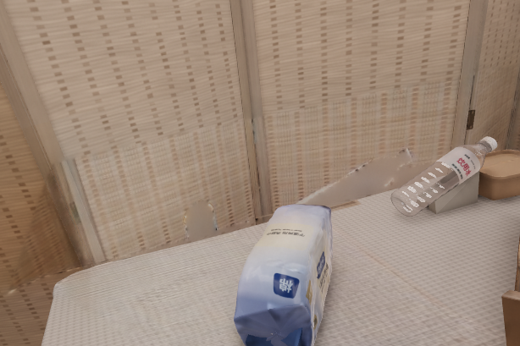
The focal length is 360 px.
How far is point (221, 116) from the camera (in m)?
0.916
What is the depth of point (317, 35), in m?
0.870
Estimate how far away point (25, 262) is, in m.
0.806
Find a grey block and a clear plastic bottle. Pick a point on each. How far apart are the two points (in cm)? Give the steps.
Grey block: at (462, 197), depth ≈ 67.2 cm
Clear plastic bottle: at (416, 200), depth ≈ 64.5 cm
Offset across the image ≈ 10.4 cm
Depth offset = 67.2 − 64.5 = 2.7 cm
Total distance = √(offset across the image² + depth offset²) = √(10.4² + 2.7²) = 10.7 cm
